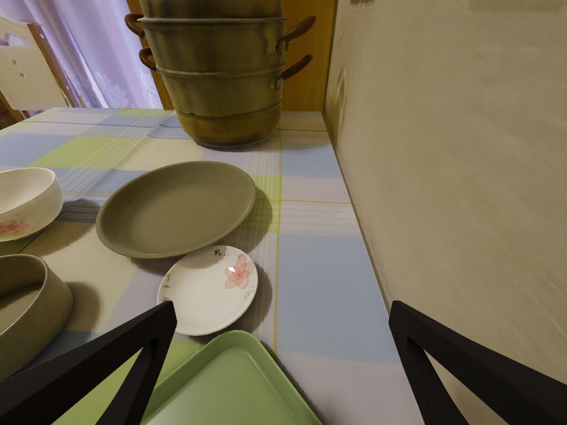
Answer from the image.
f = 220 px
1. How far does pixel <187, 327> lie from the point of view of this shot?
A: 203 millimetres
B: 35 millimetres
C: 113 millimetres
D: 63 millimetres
A
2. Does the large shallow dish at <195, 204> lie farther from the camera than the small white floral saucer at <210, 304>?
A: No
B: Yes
B
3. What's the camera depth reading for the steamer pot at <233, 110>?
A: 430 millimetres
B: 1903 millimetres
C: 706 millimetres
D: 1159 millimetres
A
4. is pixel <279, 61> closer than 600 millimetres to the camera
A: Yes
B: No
A
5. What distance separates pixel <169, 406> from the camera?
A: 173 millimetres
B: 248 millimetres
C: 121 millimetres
A
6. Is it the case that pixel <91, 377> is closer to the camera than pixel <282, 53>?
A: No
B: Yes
B
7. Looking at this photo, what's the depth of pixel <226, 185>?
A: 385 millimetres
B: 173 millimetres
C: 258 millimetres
A
